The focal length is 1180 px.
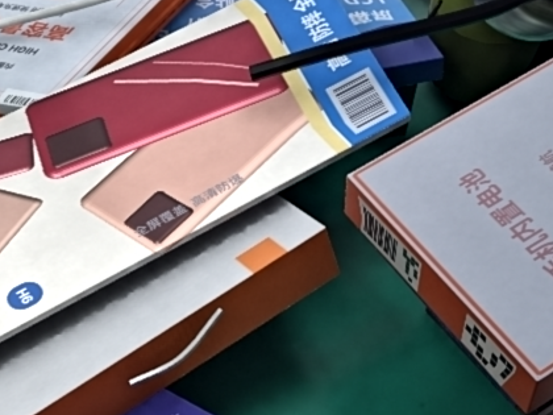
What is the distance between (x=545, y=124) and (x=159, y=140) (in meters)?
0.137

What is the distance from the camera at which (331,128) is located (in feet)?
1.445

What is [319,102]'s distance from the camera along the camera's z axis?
0.448m

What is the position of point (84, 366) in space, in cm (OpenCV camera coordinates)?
(-6.5, 5.4, 39.3)

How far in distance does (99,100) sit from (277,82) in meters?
0.068

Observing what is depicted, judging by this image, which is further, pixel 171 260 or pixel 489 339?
pixel 171 260

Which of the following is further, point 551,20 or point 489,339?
point 551,20

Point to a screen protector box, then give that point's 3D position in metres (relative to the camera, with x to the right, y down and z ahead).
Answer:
(153, 164), at (-0.045, -0.016, 0.436)

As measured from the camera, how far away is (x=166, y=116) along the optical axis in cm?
44.9

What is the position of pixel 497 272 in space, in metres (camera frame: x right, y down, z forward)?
(0.065, 0.020, 0.360)

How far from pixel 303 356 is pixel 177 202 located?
0.277 ft

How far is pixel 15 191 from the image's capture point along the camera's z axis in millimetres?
433

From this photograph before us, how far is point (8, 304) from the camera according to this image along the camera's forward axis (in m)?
0.404

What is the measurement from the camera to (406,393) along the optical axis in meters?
0.455

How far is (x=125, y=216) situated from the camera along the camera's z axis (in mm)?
423

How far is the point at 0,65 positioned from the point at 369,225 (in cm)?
18.3

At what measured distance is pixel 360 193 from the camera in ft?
1.257
